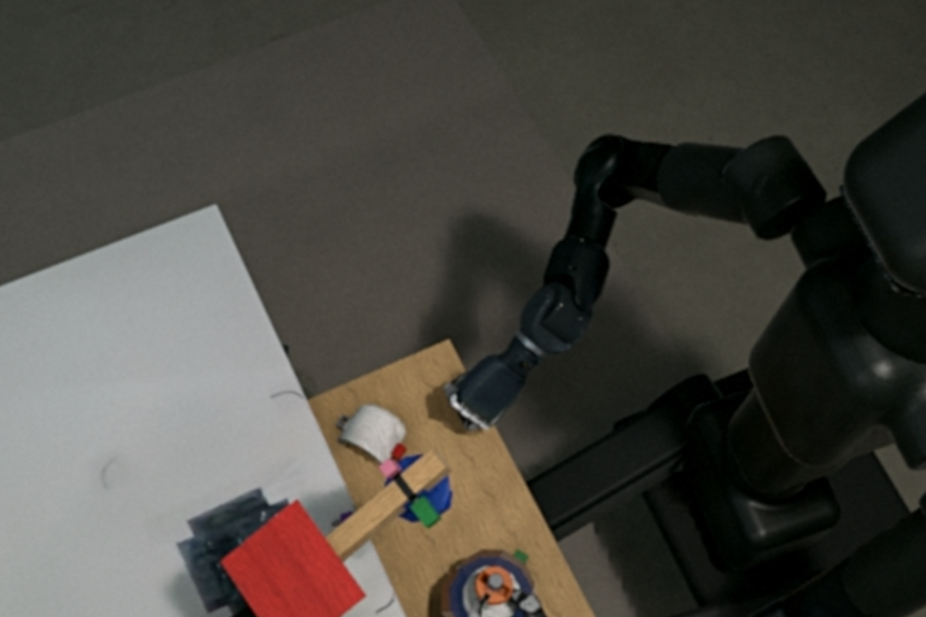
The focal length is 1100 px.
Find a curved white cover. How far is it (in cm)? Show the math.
Location: (378, 436)
Edges: (341, 415), (406, 449)
Size in the image = √((406 − 341)² + (449 − 415)²) = 73 px
Real size ≈ 11.2 cm
Depth = focal length × real size ÷ size in the image = 1100 × 11.2 ÷ 73 = 168.8 cm
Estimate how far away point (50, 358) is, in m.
1.553
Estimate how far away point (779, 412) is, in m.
1.308
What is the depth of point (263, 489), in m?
1.486
